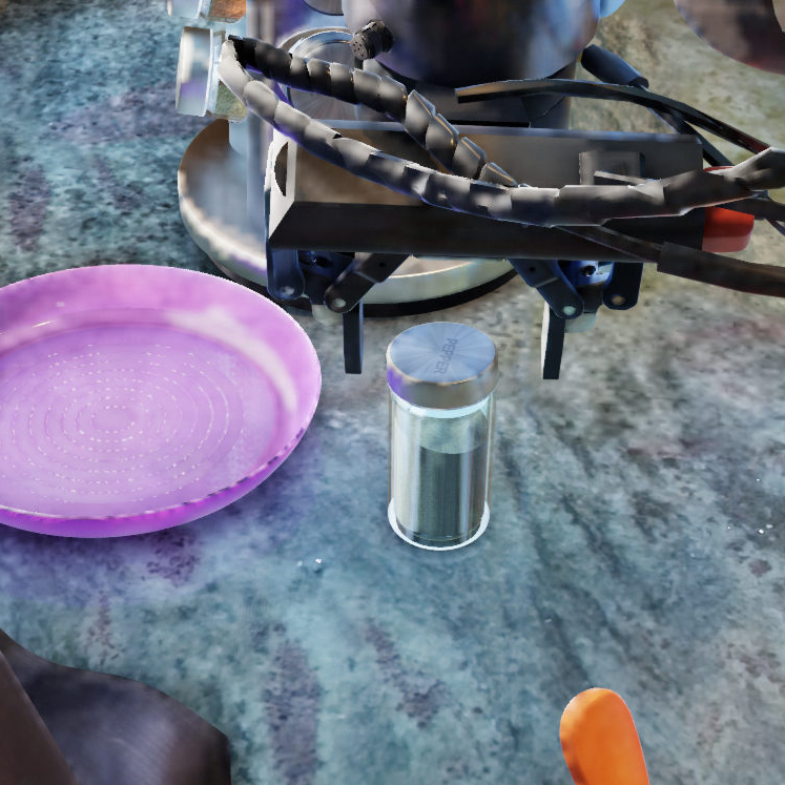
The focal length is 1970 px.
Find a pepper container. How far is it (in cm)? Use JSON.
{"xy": [448, 470], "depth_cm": 80.0}
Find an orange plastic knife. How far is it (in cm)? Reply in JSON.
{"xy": [591, 716], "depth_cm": 56.6}
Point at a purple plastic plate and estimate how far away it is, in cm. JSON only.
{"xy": [88, 449], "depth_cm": 87.0}
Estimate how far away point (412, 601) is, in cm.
80.7
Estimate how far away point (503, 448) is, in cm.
88.9
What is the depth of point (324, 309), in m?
0.756
